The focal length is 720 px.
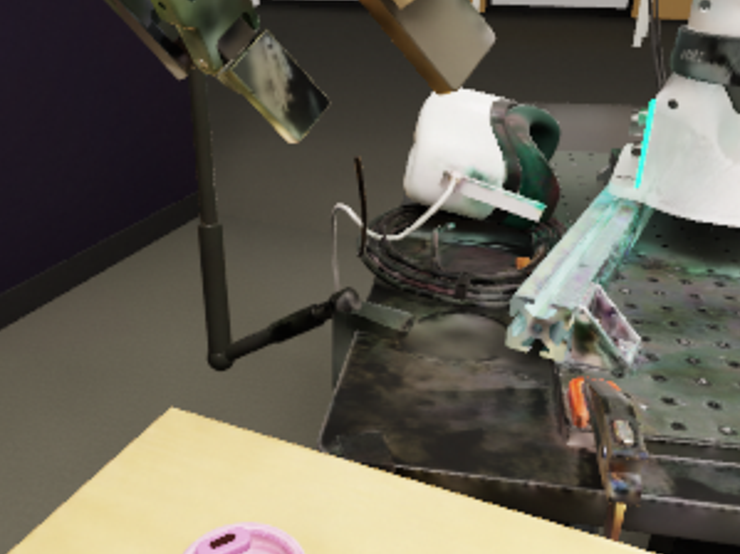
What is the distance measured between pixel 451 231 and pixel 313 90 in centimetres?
47.1

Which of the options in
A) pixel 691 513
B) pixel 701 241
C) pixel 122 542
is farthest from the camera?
pixel 701 241

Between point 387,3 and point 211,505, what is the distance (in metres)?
0.281

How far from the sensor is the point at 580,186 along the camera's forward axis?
822mm

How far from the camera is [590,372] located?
0.472 meters

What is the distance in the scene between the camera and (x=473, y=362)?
0.504 metres

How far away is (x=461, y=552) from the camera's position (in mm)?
346

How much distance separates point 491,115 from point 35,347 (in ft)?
5.309

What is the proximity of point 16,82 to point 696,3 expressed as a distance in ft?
5.983

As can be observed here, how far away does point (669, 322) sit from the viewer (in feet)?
1.755

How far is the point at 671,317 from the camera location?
54.2 cm

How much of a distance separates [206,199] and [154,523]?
277 millimetres

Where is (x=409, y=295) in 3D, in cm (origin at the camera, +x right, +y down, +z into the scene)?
(3.2, 1.6, 59.6)

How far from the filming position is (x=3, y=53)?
6.072 ft

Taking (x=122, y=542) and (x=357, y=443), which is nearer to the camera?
(x=122, y=542)

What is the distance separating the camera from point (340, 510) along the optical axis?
369 millimetres

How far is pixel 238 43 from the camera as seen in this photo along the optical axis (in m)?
0.256

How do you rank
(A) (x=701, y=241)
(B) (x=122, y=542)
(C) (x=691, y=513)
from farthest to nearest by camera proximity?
(A) (x=701, y=241), (C) (x=691, y=513), (B) (x=122, y=542)

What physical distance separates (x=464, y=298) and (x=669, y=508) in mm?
226

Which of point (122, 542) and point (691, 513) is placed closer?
point (122, 542)

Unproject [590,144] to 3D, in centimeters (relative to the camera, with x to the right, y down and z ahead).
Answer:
(30.8, -18.6, 103.7)

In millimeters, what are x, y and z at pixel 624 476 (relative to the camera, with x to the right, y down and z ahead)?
(121, 96, 352)
